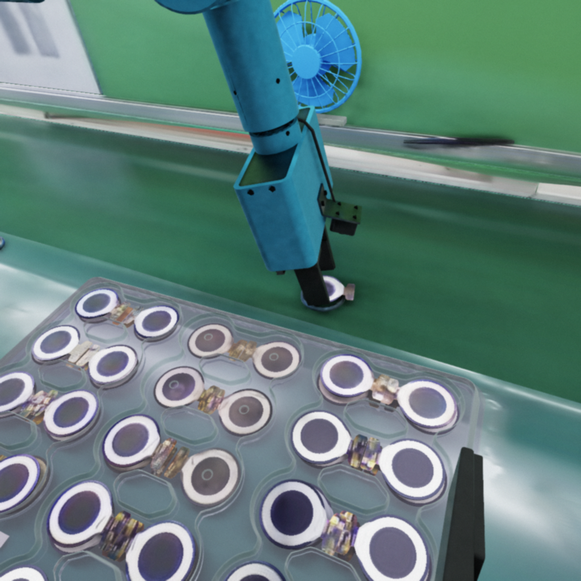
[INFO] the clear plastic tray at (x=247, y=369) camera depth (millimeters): 374
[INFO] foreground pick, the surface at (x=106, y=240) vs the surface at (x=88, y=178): surface at (x=106, y=240)
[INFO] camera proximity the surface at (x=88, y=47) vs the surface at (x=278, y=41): surface at (x=278, y=41)
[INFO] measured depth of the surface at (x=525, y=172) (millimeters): 588
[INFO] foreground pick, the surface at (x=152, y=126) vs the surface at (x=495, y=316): surface at (x=495, y=316)
